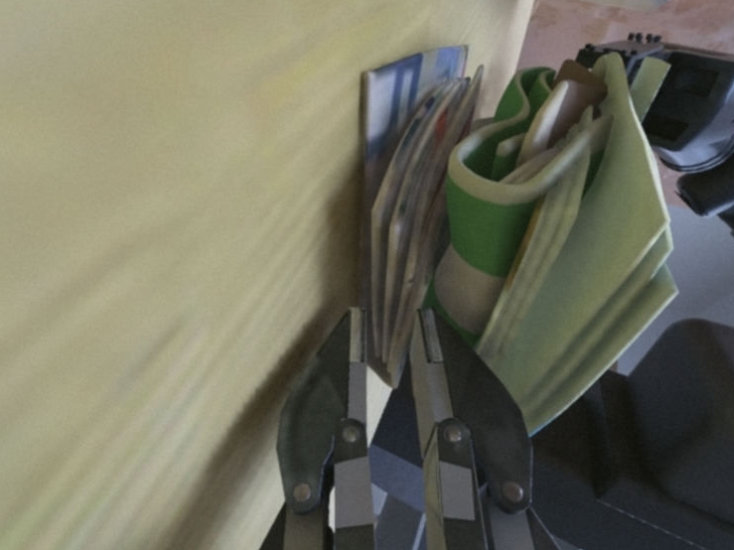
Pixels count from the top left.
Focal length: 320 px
- Find the depth of the spot at pixel (554,544). Roughly is fine. Answer in a sentence.
- That's 3 inches.
- How far does the spot at pixel (312,191) lie from the point of view of this shot? Roughly is fine. Tell me briefly.
- Estimated at 3 inches.
- How far away from the viewer does the spot at pixel (555,214) sit? Roughly is fine. Tell me briefly.
- Roughly 3 inches from the viewpoint.
- Which of the spot at pixel (461,153) or the spot at pixel (420,482) is the shorter distance from the camera? Tell me briefly.
- Looks like the spot at pixel (461,153).
- For the spot at pixel (410,32) and the spot at pixel (668,430), whose distance to the camera is larger? Tell me briefly.
- the spot at pixel (668,430)
- Distance from the spot at pixel (554,544) to the spot at pixel (410,32)? Roughly is fine. Tell me briefly.
- Close to 6 inches.
- If you measured straight from the spot at pixel (668,430) to the spot at pixel (420,482) with a ruler, what would you get? Roughly is fine. Answer in a sentence.
- It comes to 38 inches.
- How far is the spot at pixel (555,214) located from the spot at pixel (461,153)? Roughly is fine. Answer in a sentence.
- It's about 1 inch.
